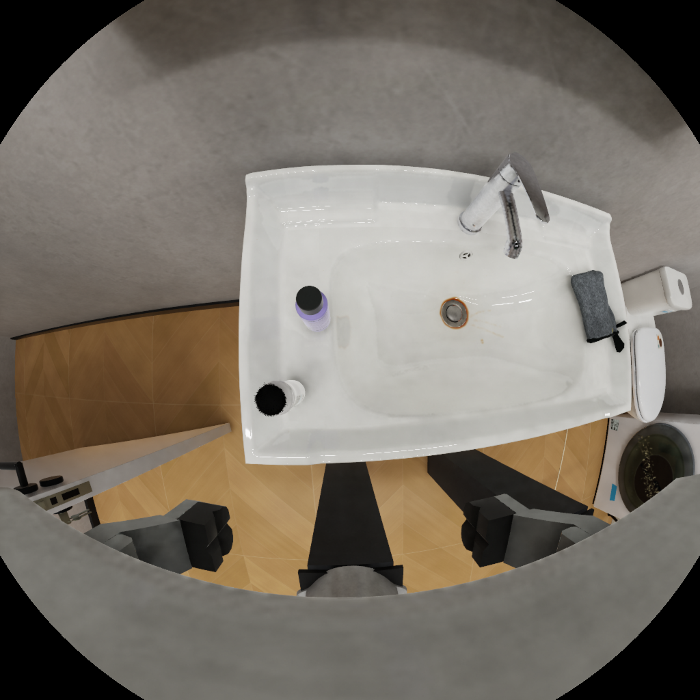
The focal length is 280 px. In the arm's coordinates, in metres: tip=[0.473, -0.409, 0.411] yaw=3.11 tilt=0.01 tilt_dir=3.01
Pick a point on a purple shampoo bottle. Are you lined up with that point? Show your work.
Purple shampoo bottle: at (314, 325)
Going straight down, the gripper lands at: (343, 408)
Error right in the picture ~ -0.039 m
Error up in the picture ~ 0.118 m
Picture right, in the arm's axes = (cos(yaw), sin(yaw)) = (cos(3.11), sin(3.11)) = (-1.000, 0.032)
Picture up, in the arm's axes = (-sin(yaw), cos(yaw)) = (-0.032, -1.000)
Move = error right * picture right + error up * picture up = -0.039 * (-1.000, 0.032) + 0.118 * (-0.032, -1.000) = (0.035, -0.119) m
New position = tip + move = (0.473, -0.409) + (0.035, -0.119) = (0.508, -0.528) m
Distance to move = sqrt(0.035**2 + (-0.119)**2) = 0.124 m
Lined up (within 0.02 m)? 0.124 >= 0.02, so no
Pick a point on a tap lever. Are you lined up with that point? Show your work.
Tap lever: at (512, 168)
Going straight down, the gripper lands at: (343, 408)
Error right in the picture ~ 0.221 m
Error up in the picture ~ 0.309 m
Picture right, in the arm's axes = (cos(yaw), sin(yaw)) = (cos(3.11), sin(3.11)) = (-1.000, 0.032)
Picture up, in the arm's axes = (-sin(yaw), cos(yaw)) = (-0.032, -1.000)
Move = error right * picture right + error up * picture up = 0.221 * (-1.000, 0.032) + 0.309 * (-0.032, -1.000) = (-0.231, -0.302) m
New position = tip + move = (0.473, -0.409) + (-0.231, -0.302) = (0.242, -0.711) m
Distance to move = sqrt((-0.231)**2 + (-0.302)**2) = 0.380 m
Lined up (within 0.02 m)? 0.380 >= 0.02, so no
